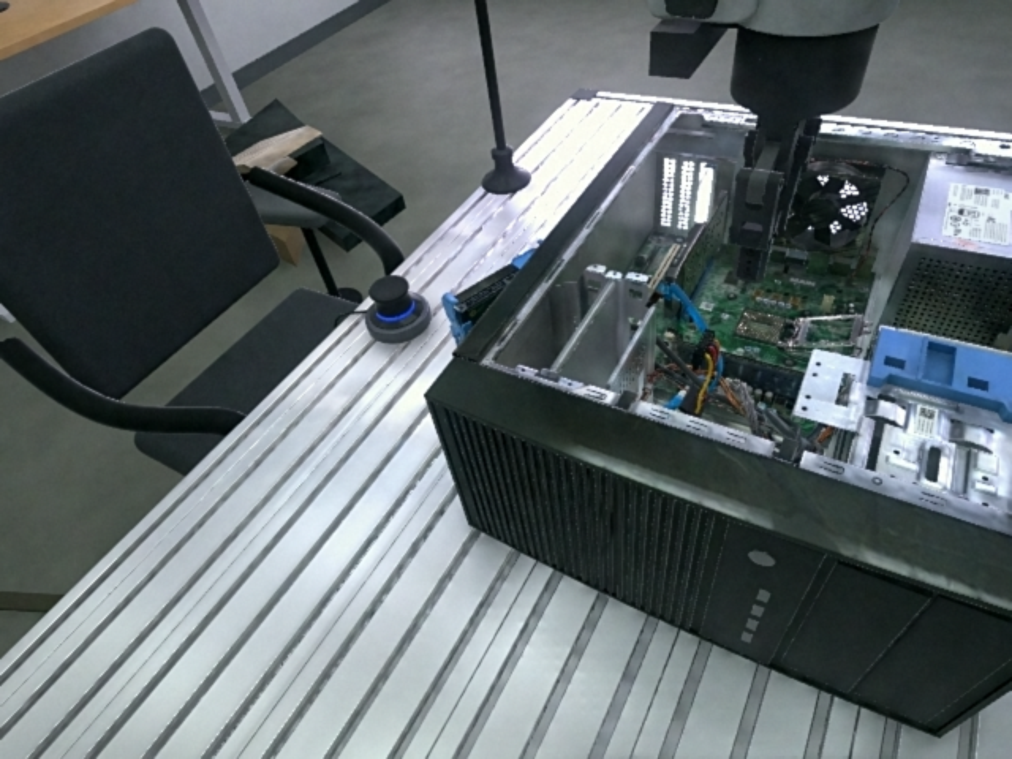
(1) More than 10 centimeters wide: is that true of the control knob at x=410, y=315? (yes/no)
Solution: no
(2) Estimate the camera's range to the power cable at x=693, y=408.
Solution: 41.2 centimeters
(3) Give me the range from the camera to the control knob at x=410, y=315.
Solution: 71.1 centimeters
